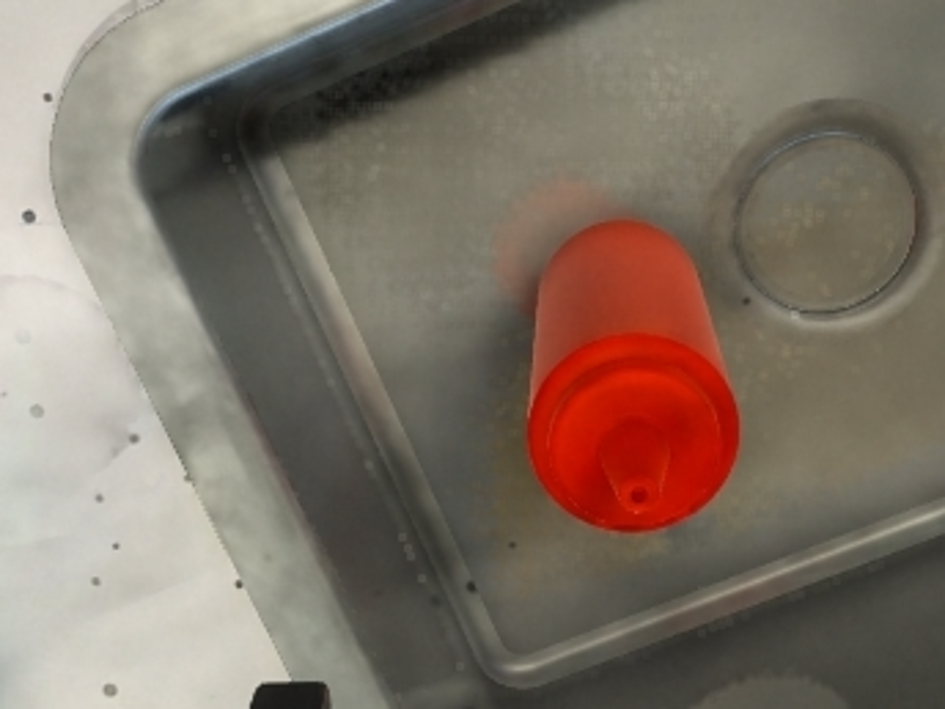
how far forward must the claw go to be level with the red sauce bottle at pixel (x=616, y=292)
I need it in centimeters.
13.3 cm
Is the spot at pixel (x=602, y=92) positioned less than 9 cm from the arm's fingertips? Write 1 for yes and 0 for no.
0
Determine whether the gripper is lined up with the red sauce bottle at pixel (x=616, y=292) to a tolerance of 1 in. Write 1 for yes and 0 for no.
1
